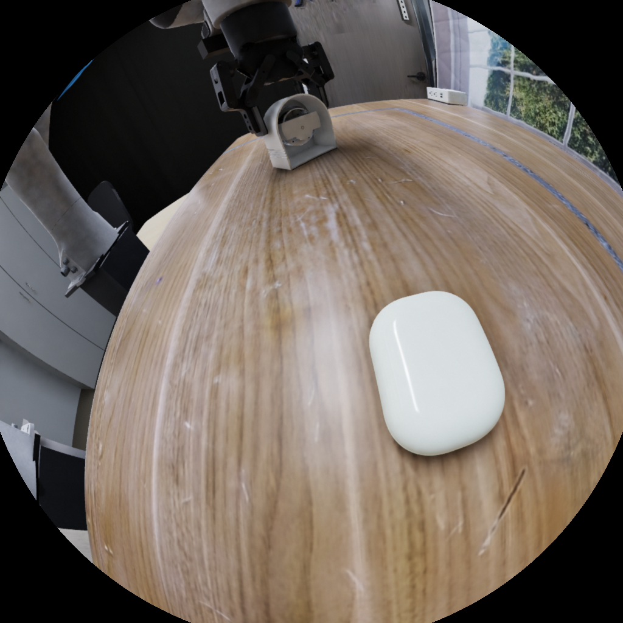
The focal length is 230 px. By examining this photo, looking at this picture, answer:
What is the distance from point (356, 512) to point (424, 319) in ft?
0.247

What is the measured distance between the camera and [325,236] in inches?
5.72

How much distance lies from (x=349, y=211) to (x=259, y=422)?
0.146 m

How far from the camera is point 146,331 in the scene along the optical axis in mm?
149

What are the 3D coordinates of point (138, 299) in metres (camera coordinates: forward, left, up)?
(0.180, 0.169, 0.012)

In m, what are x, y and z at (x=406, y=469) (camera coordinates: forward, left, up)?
(0.065, -0.035, -0.058)

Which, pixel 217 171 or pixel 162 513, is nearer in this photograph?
pixel 162 513

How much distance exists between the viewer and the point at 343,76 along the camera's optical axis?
3.490 feet

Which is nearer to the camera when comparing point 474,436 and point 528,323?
point 474,436

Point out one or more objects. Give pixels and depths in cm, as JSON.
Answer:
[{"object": "white box", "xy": [438, 97], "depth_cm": 40.3}, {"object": "small white case", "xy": [424, 392], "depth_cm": 6.0}]

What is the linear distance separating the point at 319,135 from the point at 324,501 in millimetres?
359

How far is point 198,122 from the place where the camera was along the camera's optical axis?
47.58 inches

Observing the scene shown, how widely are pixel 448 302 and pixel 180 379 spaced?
0.454ft

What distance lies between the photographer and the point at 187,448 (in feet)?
0.296

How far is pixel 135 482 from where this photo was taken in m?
0.082

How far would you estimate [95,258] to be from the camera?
0.328 metres

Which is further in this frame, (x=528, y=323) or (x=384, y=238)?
(x=384, y=238)

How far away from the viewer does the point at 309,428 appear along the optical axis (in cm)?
8.4
